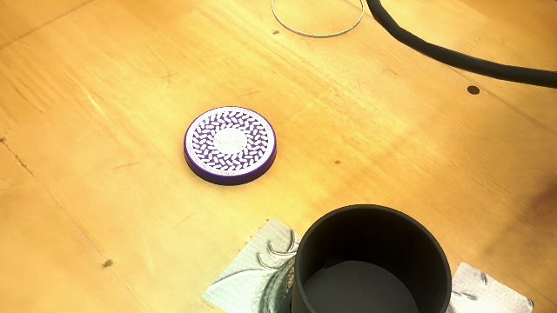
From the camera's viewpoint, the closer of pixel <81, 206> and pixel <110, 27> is pixel <81, 206>.
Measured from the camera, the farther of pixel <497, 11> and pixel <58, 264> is pixel <497, 11>.
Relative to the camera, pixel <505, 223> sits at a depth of 39.8 cm.
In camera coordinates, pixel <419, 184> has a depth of 41.6 cm.
